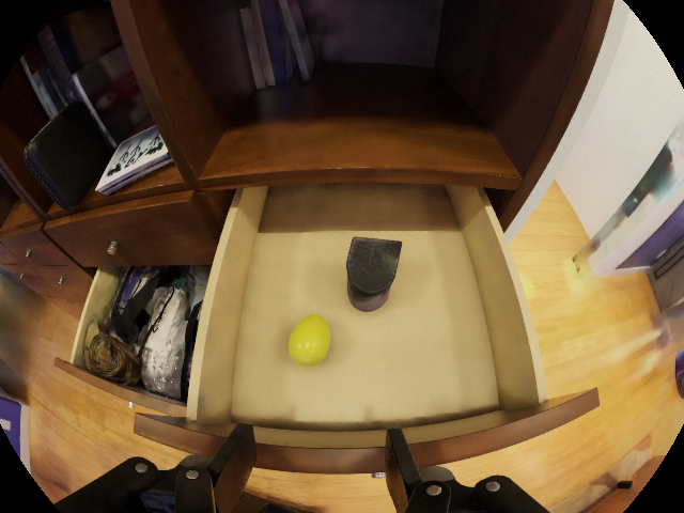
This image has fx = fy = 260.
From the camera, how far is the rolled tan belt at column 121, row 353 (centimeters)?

approximately 29cm

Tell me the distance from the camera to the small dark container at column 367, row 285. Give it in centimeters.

approximately 24cm

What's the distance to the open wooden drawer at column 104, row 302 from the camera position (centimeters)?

approximately 35cm

